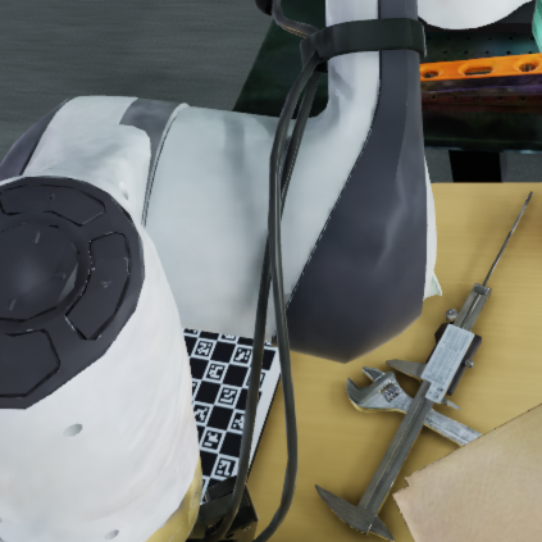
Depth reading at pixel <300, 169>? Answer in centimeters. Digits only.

29.4

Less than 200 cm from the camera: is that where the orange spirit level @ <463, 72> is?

Yes.

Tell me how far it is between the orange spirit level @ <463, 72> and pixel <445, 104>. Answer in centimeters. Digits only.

4.2

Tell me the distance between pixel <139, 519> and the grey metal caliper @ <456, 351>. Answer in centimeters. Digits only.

41.4

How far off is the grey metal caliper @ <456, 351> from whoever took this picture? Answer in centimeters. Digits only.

66.3

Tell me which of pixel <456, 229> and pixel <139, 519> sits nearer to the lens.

pixel <139, 519>

